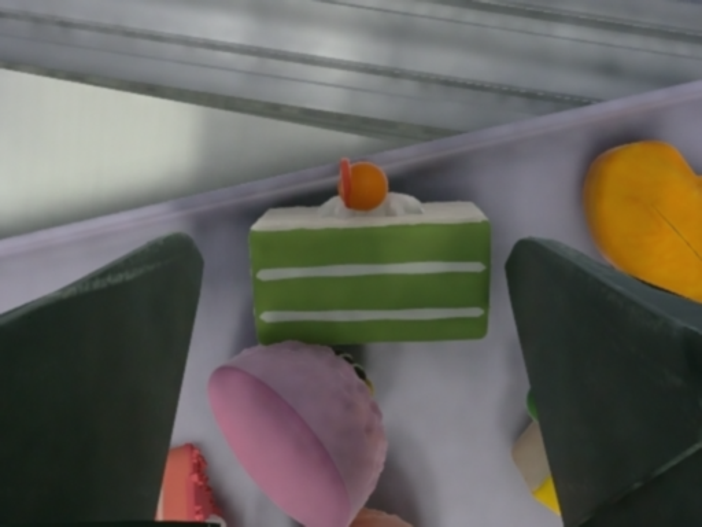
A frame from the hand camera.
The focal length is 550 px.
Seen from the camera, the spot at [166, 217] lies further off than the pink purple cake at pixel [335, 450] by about 0.036 m.
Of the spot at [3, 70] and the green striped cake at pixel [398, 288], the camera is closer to the green striped cake at pixel [398, 288].
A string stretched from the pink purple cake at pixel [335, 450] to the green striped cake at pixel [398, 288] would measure 0.045 m.
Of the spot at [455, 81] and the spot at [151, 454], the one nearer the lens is the spot at [151, 454].
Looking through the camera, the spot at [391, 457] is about 0.189 m away.
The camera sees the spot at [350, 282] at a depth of 0.149 m.
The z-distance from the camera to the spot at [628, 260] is 0.166 m.
